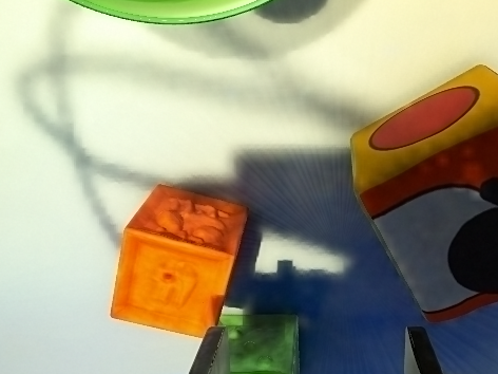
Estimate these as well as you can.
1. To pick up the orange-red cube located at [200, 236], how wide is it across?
Approximately 5.3 cm.
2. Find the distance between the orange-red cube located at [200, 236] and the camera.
Approximately 24.2 cm.
